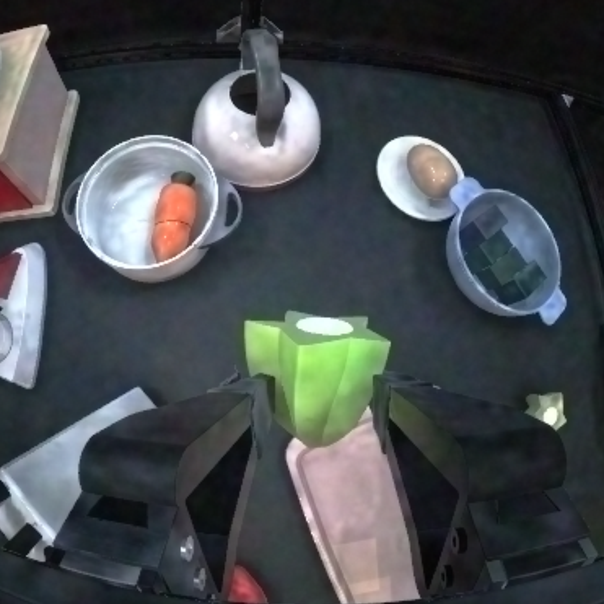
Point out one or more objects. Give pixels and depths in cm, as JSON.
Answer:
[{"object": "white pot", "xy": [129, 189], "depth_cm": 34.4}, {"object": "white kettle", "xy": [238, 132], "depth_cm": 31.1}, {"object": "brown oval toy food", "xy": [430, 179], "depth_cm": 35.4}, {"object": "white toy iron", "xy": [8, 300], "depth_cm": 28.4}]

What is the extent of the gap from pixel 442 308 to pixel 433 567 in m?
0.309

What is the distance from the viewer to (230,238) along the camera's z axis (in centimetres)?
35.3

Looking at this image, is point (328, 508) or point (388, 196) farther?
point (388, 196)

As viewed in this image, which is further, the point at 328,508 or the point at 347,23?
the point at 347,23

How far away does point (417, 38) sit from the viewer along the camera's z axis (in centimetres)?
40.7

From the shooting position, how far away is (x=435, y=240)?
0.382 meters

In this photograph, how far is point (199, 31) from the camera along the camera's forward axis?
15.13 inches

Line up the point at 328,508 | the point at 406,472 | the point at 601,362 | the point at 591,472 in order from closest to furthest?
the point at 406,472 → the point at 328,508 → the point at 591,472 → the point at 601,362

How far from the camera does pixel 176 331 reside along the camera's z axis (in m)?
0.329

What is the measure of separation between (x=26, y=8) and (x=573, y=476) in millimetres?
775

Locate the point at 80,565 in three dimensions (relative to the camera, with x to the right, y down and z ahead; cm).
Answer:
(-3.5, 4.1, 4.8)

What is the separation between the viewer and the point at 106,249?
0.327 m

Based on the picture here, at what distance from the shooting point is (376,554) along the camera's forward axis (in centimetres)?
30.6

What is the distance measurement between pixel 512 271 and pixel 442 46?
30.4 cm

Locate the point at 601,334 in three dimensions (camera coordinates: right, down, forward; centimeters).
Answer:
(35.1, 4.2, 39.1)

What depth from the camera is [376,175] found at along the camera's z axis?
0.389 metres

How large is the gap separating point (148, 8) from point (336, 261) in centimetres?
33.5
